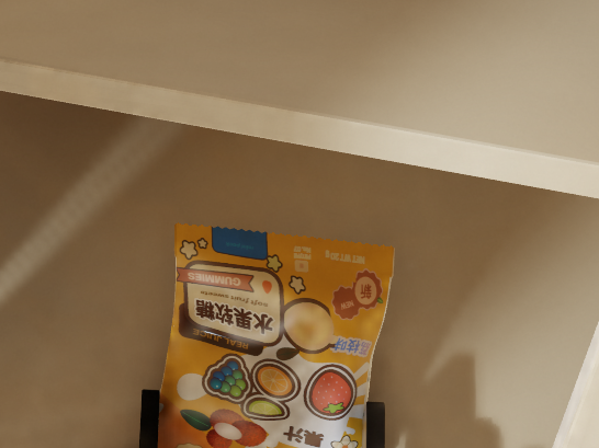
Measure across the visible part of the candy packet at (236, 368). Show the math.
True span ≈ 8.1 cm
Opposite edges: (165, 360), (369, 383)
Span in pixels = √((369 - 165)² + (383 - 360)²) = 205 px
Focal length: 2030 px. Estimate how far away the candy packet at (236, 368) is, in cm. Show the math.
Distance = focal length × true span / span in pixels = 2030 × 8.1 / 205 = 80.2 cm
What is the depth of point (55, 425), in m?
0.83
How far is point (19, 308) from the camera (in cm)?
86.4
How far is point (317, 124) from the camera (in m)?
0.61
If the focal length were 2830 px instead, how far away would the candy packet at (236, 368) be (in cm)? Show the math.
Distance = focal length × true span / span in pixels = 2830 × 8.1 / 205 = 111.8 cm
